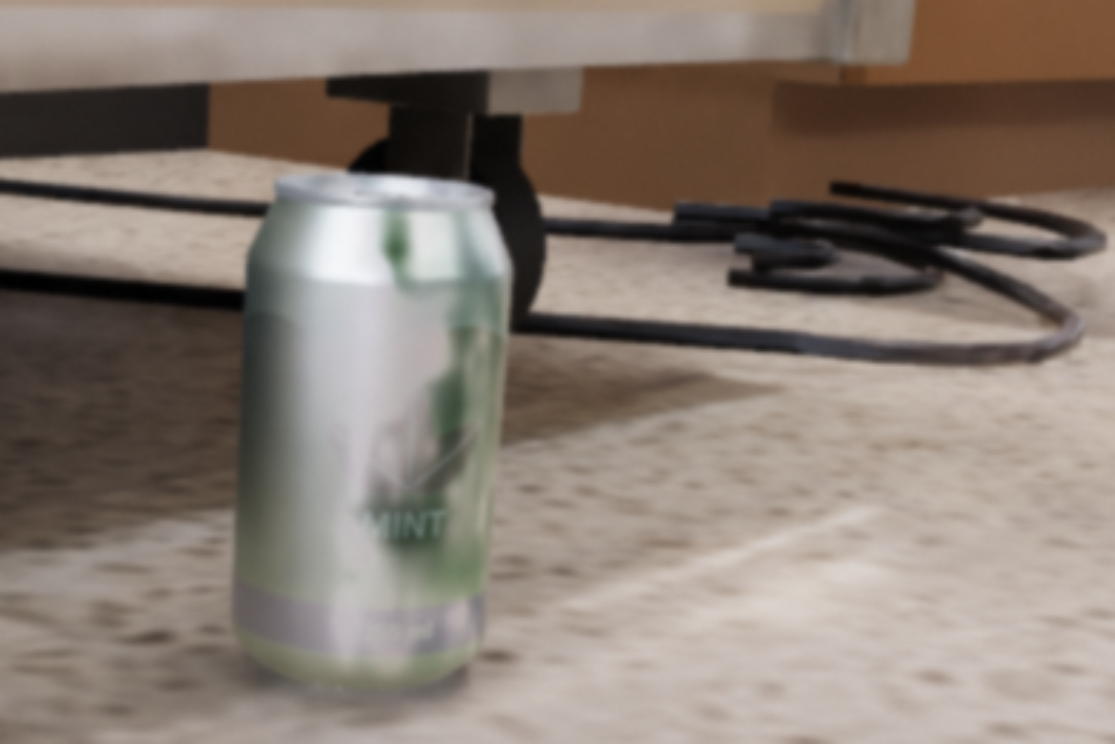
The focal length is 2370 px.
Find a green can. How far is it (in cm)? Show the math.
Pixel: (378, 356)
Edge pixels: (359, 689), (383, 174)
Apparent size = sqrt((383 - 359)^2 + (689 - 174)^2) = 516 px
Actual size ≈ 13.3 cm
Depth = focal length * actual size / apparent size = 2370 * 13.3 / 516 = 61.1 cm
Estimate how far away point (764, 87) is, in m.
1.649
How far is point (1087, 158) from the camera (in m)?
2.079
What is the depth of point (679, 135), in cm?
170.0
